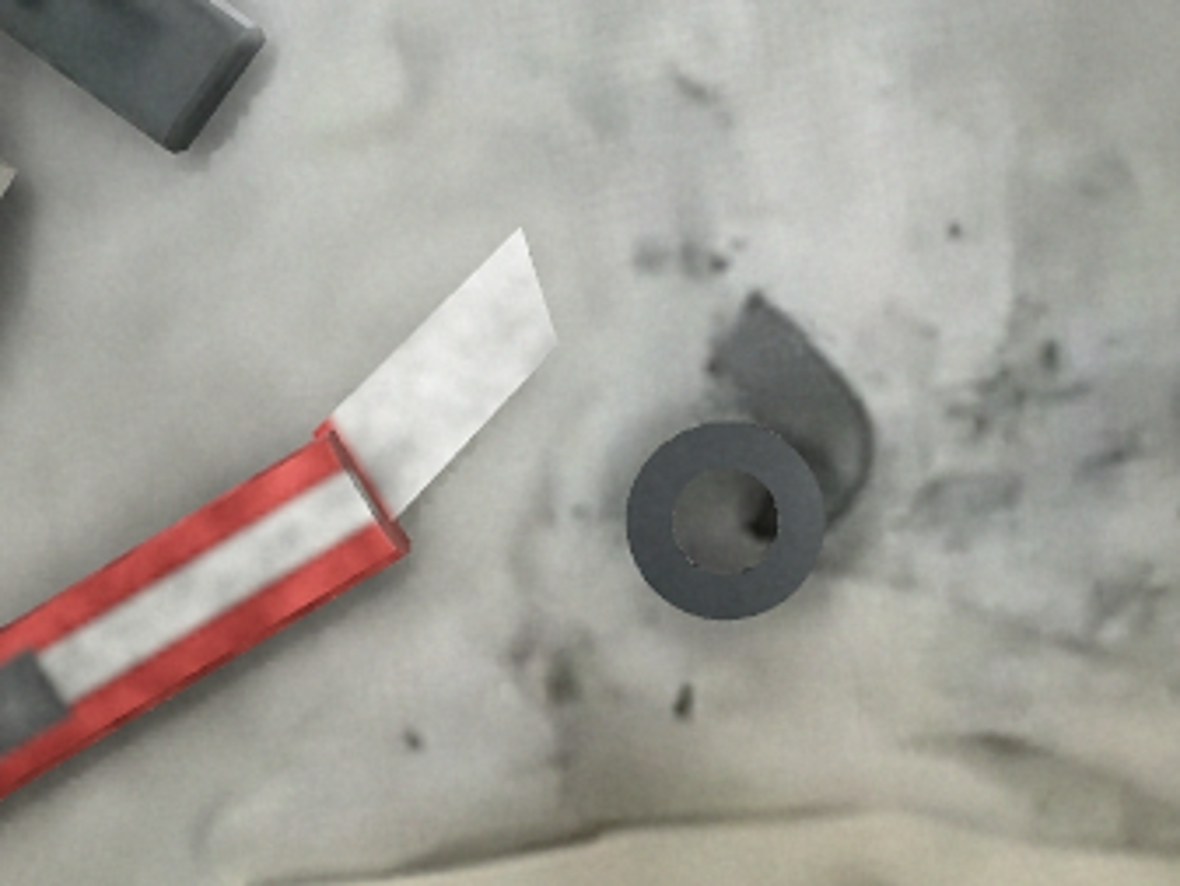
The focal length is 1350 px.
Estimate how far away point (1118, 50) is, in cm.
19.2
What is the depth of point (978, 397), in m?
0.193
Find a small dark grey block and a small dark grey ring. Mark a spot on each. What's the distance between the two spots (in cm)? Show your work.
Small dark grey block: pixel (176, 26), depth ≈ 18.0 cm
Small dark grey ring: pixel (807, 520), depth ≈ 17.6 cm
Offset in the image plane ≈ 10.6 cm
Depth offset = 18.0 - 17.6 = 0.4 cm
Distance = √(offset in the image plane² + depth offset²) = √(10.6² + 0.4²) = 10.6 cm
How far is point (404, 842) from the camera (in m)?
0.193
